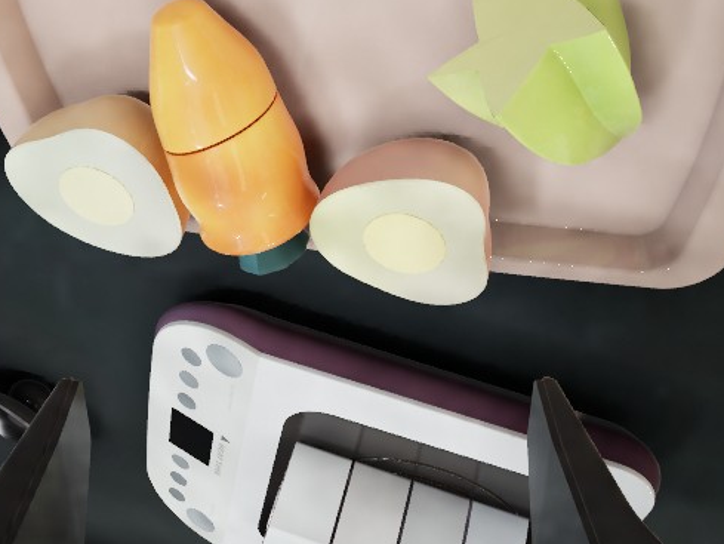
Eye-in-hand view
Q1. Roughly how far is the toy carrot at (237, 202) from the halved toy food at (421, 215) in the actual scene (centimeters)? Digits only.
A1. 4.9

Q2. Order the halved toy food at (421, 215) and the spot at (333, 433) by distance to the camera: which is closest?
A2. halved toy food at (421, 215)

Q3. Distance of the toy carrot at (237, 202) from the lens (centimeters)? Digits only.
A3. 27.6

Q4. Report the depth value at the spot at (396, 211). Answer in centimeters. Digits only.
A4. 27.5

Q5. Range to the spot at (34, 27) (centimeters)? Digits only.
A5. 29.7

Q6. Where along the depth axis is the spot at (210, 37), counting from the camera (centimeters)? Digits only.
A6. 26.1

